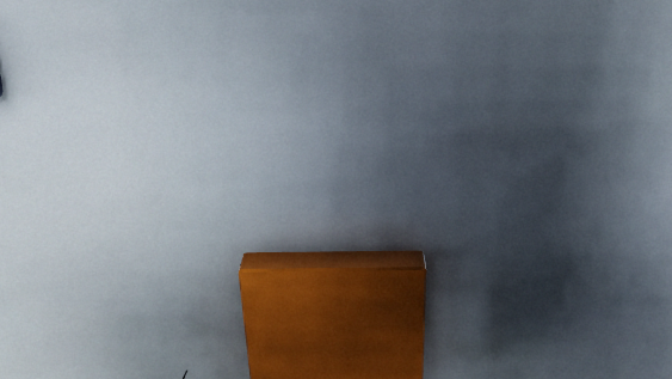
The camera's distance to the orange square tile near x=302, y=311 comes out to 101 millimetres.
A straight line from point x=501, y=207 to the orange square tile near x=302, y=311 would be 31 millimetres long.
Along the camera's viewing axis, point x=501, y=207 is 98 millimetres out.
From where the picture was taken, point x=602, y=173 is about 96 millimetres away.
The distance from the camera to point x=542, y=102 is 91 millimetres.
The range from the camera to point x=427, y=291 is 105 millimetres.
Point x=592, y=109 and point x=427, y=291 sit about 34 millimetres from each other.
